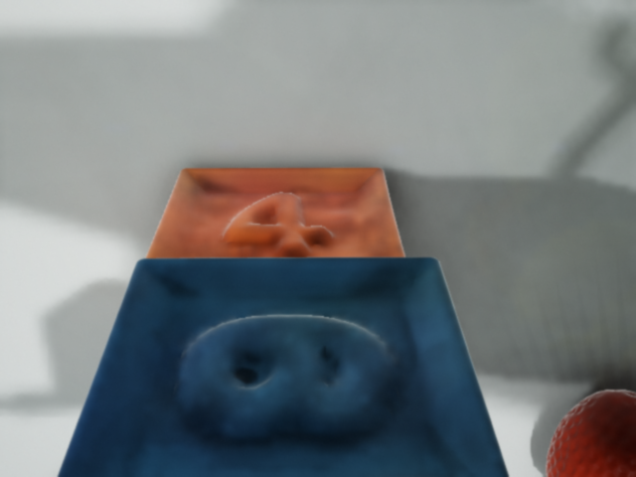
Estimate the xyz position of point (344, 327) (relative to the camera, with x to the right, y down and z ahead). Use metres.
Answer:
(0.004, 0.014, 0.109)

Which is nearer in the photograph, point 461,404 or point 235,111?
point 461,404

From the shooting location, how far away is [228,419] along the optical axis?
93 mm

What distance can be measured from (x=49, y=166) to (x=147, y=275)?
80 mm

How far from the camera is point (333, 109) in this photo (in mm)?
177

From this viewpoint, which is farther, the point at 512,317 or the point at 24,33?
the point at 512,317

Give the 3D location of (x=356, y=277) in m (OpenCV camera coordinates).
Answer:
(0.007, 0.007, 0.122)

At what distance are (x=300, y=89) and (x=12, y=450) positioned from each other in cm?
15.5

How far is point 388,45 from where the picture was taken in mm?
169

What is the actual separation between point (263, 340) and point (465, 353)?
0.030m

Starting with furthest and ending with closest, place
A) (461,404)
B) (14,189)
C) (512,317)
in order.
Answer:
(512,317), (14,189), (461,404)

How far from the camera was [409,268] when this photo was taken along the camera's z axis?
123 millimetres

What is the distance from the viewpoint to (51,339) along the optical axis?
210mm

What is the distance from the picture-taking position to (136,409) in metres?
0.096

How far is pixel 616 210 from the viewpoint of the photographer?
19.1 cm

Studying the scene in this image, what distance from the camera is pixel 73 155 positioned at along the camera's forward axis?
182 mm

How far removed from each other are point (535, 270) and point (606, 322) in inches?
1.18

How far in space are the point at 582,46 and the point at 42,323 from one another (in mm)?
167

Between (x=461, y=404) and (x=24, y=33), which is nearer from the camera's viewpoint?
(x=461, y=404)

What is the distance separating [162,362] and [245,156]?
87 millimetres

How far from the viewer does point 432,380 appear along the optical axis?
101mm

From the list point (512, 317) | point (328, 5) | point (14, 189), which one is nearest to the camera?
point (328, 5)

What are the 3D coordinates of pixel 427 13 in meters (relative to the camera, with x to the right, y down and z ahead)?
(0.026, -0.053, 0.166)
